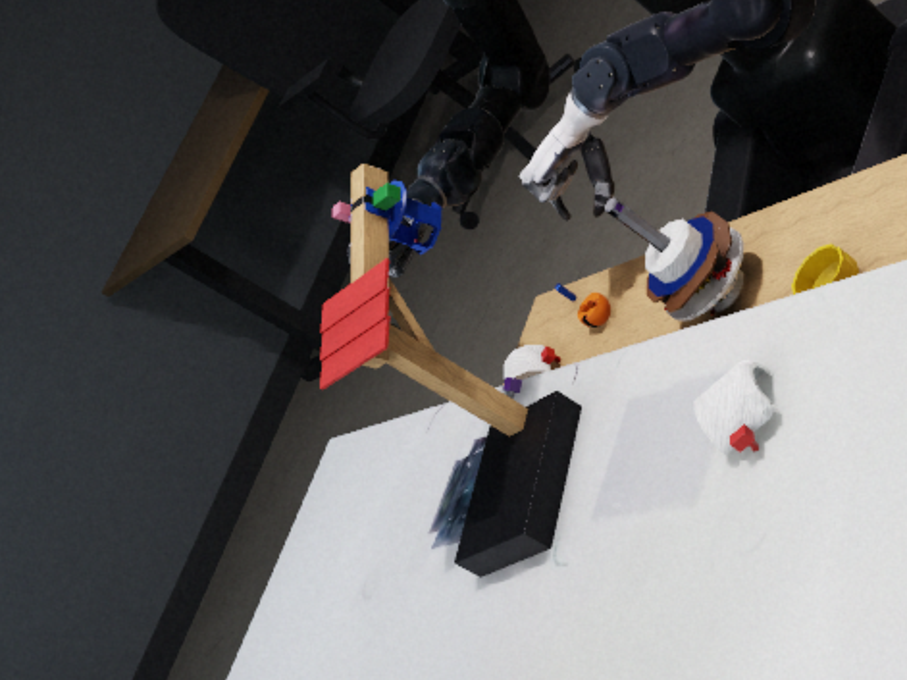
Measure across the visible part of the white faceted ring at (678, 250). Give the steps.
Real size ≈ 10.6 cm
Opposite edges: (650, 288), (704, 217)
Apparent size = √((704 - 650)² + (288 - 217)²) = 89 px
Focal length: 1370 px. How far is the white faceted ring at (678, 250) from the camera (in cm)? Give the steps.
Distance from the camera = focal length · real size / apparent size = 1370 · 10.6 / 89 = 163.2 cm
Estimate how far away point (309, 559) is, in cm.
198.4
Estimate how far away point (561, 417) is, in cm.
156.9
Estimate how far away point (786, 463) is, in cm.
126.2
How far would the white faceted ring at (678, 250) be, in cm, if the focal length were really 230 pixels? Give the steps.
Distance from the camera = focal length · real size / apparent size = 230 · 10.6 / 89 = 27.4 cm
